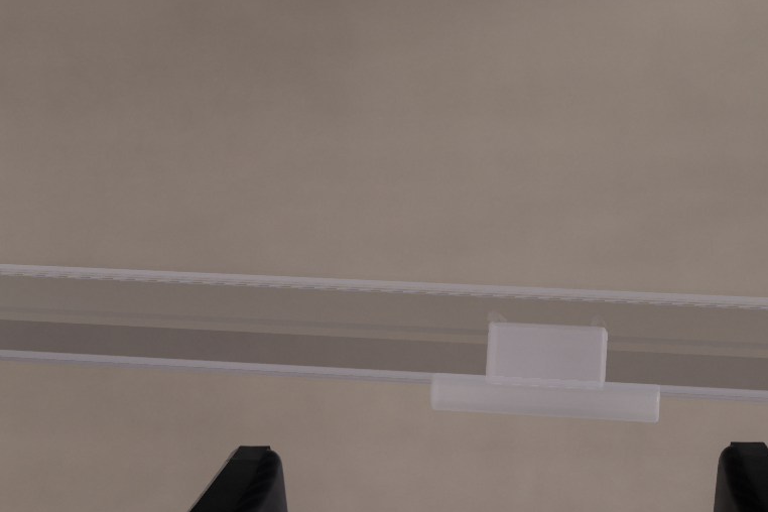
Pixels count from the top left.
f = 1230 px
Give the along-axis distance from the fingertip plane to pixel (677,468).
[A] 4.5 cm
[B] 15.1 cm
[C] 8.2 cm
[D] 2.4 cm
[C]
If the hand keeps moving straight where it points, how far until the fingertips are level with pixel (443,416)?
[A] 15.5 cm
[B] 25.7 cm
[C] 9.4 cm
[C]
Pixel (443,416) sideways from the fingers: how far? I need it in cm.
1.4 cm to the left.
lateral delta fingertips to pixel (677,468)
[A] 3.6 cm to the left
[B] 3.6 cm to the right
[B]
